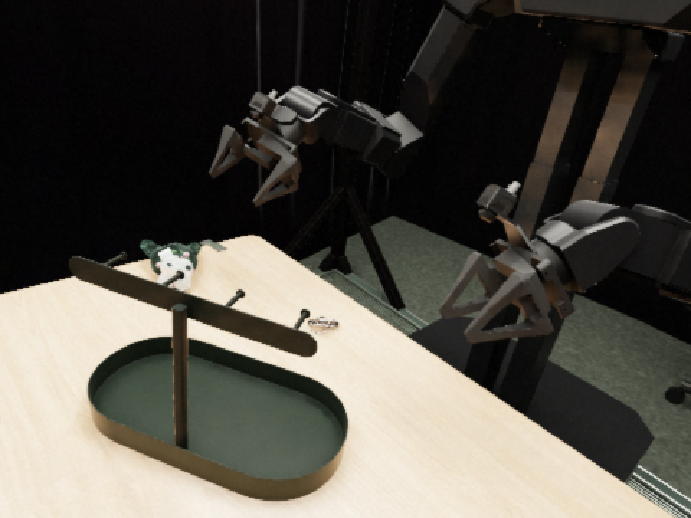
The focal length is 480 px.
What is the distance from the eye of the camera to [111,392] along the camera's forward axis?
55.2cm

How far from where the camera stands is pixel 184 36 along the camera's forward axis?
157.2 centimetres

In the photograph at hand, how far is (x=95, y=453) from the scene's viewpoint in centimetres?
48.0

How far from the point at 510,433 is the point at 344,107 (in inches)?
22.43

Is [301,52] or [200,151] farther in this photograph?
[301,52]

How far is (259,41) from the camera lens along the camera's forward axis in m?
1.746

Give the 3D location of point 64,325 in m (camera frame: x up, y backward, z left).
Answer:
(-0.090, -0.647, 0.380)

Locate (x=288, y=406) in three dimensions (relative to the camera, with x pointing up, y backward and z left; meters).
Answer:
(-0.173, -0.568, 0.067)

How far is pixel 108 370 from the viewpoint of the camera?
56.8 cm

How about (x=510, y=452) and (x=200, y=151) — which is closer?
(x=510, y=452)

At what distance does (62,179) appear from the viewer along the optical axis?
1552 mm

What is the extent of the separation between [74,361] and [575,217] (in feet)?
1.979

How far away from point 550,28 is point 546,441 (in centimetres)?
63.3

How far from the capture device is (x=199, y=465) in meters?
0.462

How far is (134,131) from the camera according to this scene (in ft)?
5.388

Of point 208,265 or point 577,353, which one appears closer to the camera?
point 208,265

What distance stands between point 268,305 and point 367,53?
1.314 metres

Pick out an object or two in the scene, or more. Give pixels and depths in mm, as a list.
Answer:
- dark green peg stand (249, 441): 517 mm
